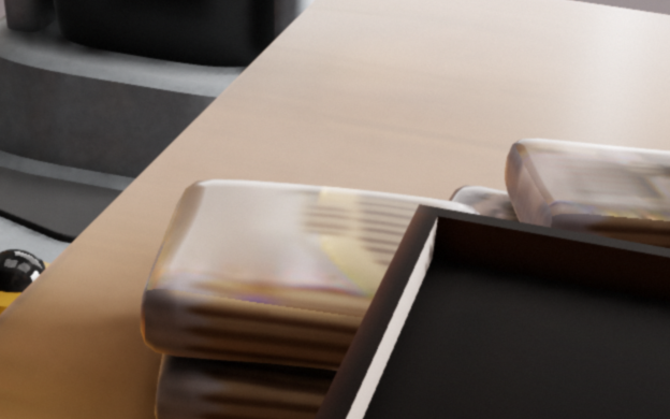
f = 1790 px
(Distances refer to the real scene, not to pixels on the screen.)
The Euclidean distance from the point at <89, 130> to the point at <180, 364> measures 796 mm.
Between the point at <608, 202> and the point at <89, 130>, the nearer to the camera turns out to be the point at <608, 202>.
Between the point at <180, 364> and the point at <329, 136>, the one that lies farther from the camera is the point at <329, 136>.
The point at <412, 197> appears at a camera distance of 395 mm.
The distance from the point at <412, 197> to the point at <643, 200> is 55 mm.
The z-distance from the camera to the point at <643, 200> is 410 mm.
